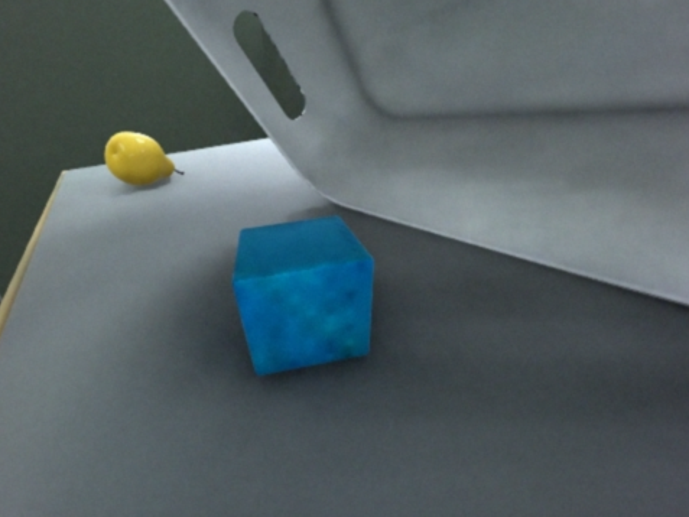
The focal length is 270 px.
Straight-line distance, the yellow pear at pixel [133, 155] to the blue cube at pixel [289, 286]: 381 millimetres.
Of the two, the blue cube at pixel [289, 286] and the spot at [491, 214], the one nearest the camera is the blue cube at pixel [289, 286].
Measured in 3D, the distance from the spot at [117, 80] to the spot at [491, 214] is 1191 millimetres.
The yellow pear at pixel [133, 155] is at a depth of 312 millimetres.
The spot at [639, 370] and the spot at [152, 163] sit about 450 millimetres from each other.
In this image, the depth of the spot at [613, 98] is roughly 166 millimetres.
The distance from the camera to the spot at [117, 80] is 788 millimetres.
